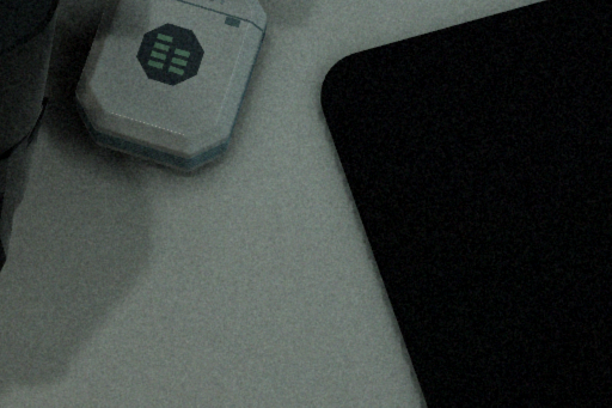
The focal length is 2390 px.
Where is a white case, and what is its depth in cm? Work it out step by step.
Pixel: (189, 67)
Endpoints: (94, 38), (247, 88)
Span in the image = sqrt((247 - 94)^2 + (88 - 38)^2) = 161 px
Real span ≈ 4.5 cm
Distance = focal length * real span / span in the image = 2390 * 4.5 / 161 = 66.8 cm
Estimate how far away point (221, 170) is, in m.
0.67
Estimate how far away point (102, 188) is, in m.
0.67
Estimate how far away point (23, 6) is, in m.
0.47
